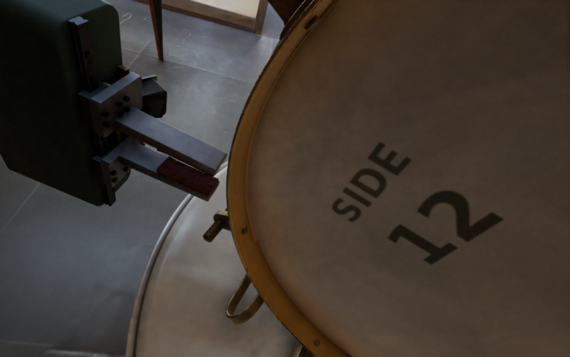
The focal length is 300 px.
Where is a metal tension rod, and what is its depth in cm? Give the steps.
Location: (215, 227)
Endpoints: (205, 240), (223, 219)
Size in the image = √((223 - 205)² + (240 - 219)²) = 28 px
Real size ≈ 1.6 cm
Distance = focal length · real size / size in the image = 300 · 1.6 / 28 = 17.1 cm
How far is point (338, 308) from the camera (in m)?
0.197
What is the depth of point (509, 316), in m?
0.136
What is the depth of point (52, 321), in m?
0.598
